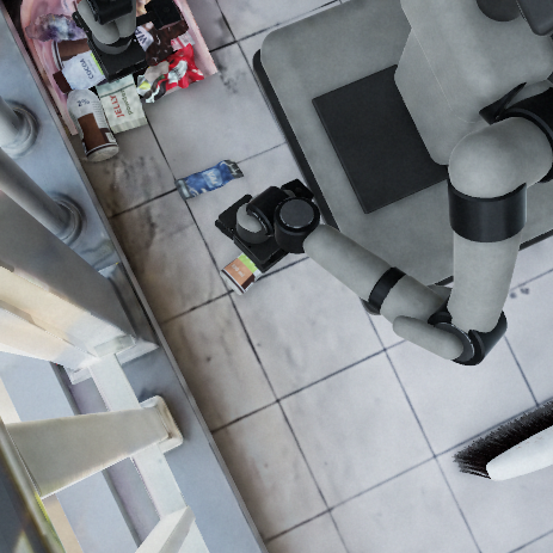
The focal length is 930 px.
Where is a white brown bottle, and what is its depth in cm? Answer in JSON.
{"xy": [96, 135], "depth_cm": 154.5}
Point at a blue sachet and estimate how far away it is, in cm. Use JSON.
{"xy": [185, 184], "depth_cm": 160.2}
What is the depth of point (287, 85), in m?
1.455
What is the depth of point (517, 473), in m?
1.495
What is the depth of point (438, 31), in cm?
105.8
